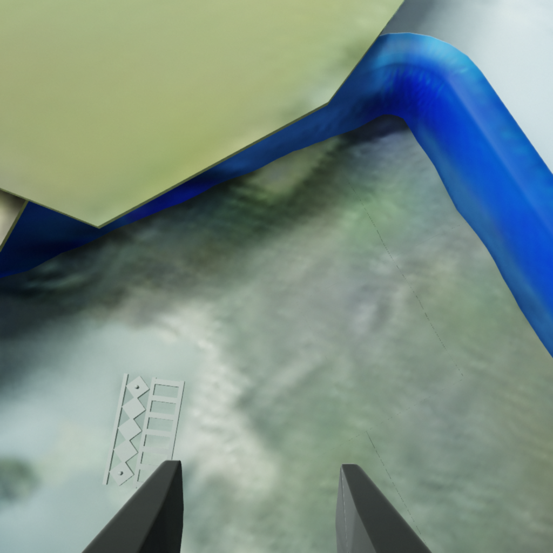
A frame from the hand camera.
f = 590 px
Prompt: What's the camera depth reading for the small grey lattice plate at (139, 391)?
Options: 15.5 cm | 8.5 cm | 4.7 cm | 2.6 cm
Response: 15.5 cm

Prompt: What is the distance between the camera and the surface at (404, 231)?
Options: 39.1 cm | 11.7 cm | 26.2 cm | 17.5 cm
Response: 17.5 cm

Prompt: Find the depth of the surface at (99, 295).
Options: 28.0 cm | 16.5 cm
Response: 16.5 cm

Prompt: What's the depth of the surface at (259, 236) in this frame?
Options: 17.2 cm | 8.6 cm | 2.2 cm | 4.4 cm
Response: 17.2 cm

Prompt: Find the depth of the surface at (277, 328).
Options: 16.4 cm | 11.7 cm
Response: 16.4 cm

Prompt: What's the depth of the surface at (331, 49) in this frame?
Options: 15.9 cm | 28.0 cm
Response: 15.9 cm

